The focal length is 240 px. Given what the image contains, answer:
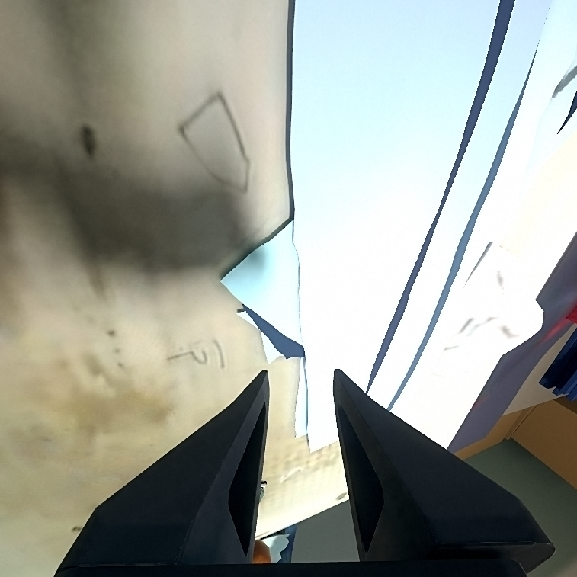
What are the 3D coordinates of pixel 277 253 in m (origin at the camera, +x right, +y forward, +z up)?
(-0.007, 0.183, 0.022)

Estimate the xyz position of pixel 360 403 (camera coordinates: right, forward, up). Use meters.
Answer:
(0.024, 0.070, -0.039)

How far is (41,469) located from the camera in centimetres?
18.6

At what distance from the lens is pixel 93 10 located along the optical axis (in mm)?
130

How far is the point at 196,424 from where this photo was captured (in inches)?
8.67

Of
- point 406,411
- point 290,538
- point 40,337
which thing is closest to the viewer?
point 40,337

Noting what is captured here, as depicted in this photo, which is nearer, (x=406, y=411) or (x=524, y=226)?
(x=524, y=226)

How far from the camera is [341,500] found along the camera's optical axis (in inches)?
15.11

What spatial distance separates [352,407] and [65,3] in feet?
0.669

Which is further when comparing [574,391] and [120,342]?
[574,391]

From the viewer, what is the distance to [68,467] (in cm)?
19.3

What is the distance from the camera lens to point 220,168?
162 mm

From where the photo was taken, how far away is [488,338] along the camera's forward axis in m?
0.305

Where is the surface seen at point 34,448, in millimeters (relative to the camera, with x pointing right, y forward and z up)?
(-205, 179, -133)

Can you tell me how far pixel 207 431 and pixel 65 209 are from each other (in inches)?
6.12

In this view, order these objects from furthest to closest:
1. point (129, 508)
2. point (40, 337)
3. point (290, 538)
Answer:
point (290, 538) > point (40, 337) > point (129, 508)

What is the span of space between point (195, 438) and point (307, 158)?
0.546 ft

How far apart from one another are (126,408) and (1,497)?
0.429ft

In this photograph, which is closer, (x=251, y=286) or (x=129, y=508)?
(x=129, y=508)

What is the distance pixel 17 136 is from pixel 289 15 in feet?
0.493

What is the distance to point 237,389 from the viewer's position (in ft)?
0.727

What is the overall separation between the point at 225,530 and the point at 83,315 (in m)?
0.173

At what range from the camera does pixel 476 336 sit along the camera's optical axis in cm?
29.9
